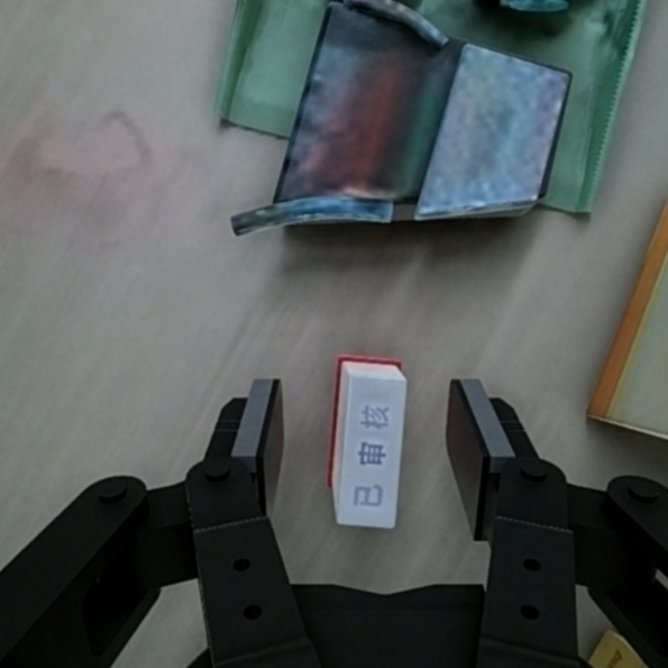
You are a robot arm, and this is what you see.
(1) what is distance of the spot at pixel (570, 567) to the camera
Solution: 9.1cm
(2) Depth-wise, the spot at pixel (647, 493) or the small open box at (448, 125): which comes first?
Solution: The spot at pixel (647, 493)
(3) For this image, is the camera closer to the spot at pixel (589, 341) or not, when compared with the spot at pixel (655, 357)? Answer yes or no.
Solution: No
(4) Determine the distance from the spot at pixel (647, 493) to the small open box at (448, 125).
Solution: 10.6cm
